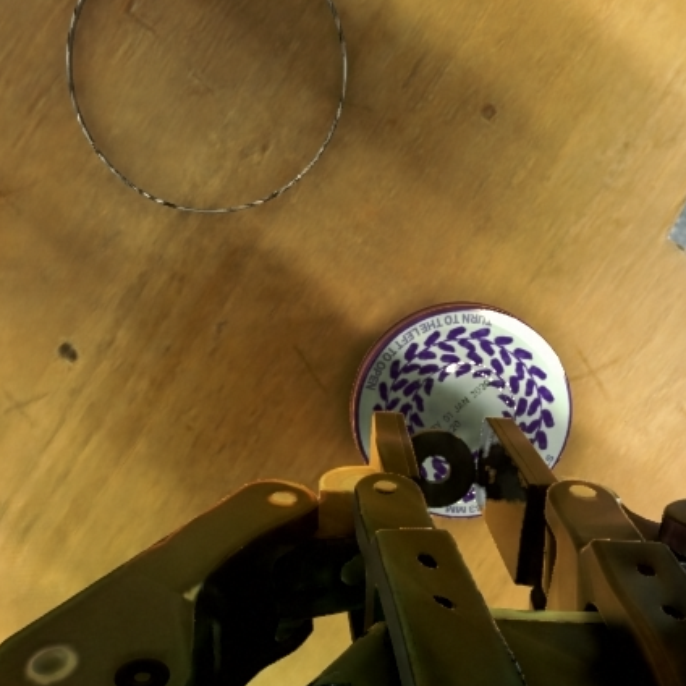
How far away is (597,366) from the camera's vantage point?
216mm

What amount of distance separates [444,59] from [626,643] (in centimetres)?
16.6

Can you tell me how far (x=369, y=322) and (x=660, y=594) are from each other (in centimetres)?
13.3

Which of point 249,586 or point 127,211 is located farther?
point 127,211

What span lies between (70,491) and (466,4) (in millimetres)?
187

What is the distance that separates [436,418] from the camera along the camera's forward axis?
0.209m

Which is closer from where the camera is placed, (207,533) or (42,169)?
(207,533)

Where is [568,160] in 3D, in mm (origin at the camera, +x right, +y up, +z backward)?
(66, 53, -207)

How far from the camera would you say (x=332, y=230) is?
20.8 cm

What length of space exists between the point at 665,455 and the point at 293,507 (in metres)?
0.154

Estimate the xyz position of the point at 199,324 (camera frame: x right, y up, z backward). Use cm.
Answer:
(-4.3, 0.6, -21.1)

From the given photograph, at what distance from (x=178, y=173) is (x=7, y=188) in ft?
0.166

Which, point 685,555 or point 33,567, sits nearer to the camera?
point 685,555

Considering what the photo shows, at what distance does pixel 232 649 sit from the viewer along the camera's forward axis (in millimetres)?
98

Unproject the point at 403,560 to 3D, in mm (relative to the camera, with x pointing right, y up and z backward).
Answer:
(8, -29, -91)

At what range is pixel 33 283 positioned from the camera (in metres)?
0.207

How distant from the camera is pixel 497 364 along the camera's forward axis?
0.678 feet

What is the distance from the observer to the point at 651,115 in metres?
0.206

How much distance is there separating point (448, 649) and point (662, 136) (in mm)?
180

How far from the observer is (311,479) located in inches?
8.59

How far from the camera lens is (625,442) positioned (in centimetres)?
21.9
